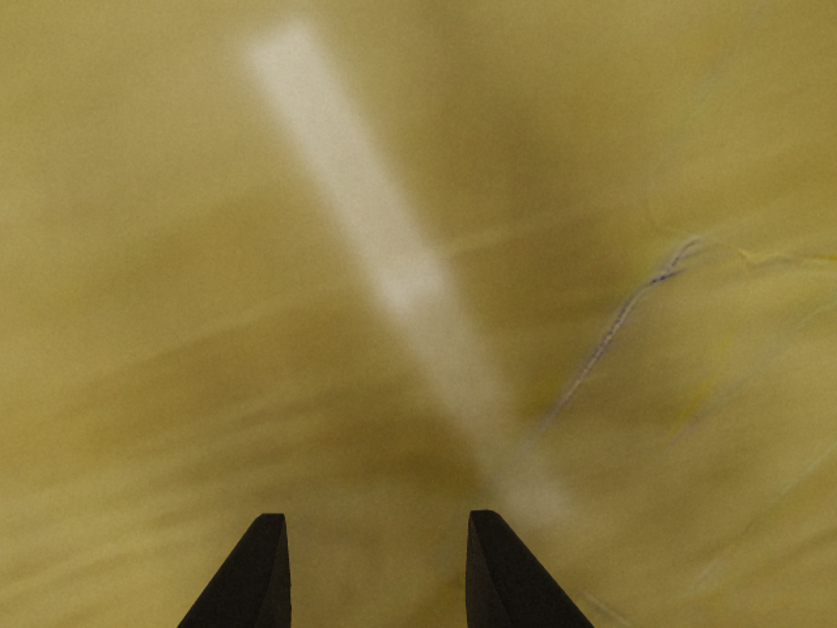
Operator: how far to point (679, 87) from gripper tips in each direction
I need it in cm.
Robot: right by 5.4 / up by 3.2 / forward by 8.1
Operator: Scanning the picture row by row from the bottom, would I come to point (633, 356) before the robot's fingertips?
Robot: no
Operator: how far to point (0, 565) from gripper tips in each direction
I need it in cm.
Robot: left by 7.6 / down by 6.3 / forward by 5.7
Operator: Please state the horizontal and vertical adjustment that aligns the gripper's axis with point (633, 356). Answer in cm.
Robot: right by 4.9 / down by 1.4
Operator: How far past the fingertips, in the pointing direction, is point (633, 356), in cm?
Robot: 6.4
